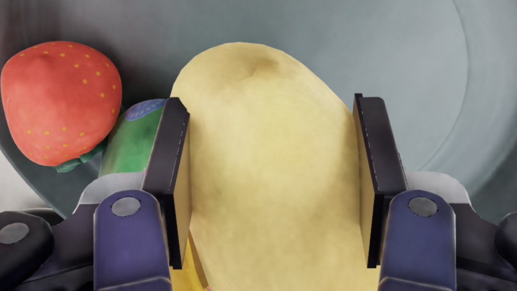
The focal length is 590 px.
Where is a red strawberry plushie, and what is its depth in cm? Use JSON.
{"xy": [44, 121], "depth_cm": 23.3}
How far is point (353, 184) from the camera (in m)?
0.14
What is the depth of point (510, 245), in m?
0.10
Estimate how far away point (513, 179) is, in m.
0.26
